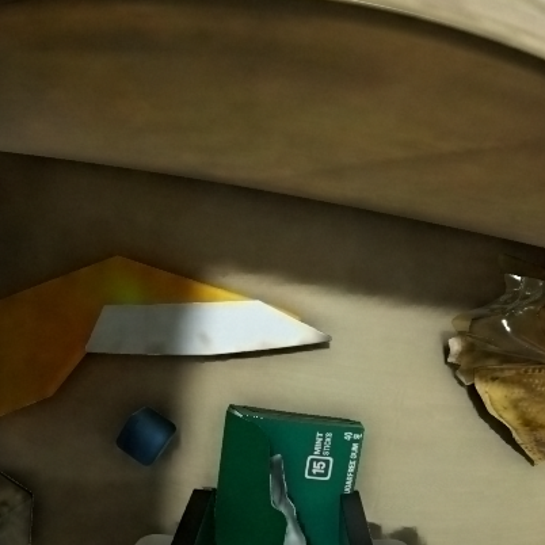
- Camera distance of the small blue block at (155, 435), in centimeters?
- It's about 12.3 cm away.
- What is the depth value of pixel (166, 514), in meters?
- Somewhere near 0.138 m.
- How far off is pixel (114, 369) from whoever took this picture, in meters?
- It's about 0.146 m away.
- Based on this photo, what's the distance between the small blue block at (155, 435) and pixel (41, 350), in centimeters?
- Somewhere around 6.2 cm.
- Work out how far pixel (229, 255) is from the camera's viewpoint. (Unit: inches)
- Estimated at 5.8 in.
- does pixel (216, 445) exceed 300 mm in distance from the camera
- No.
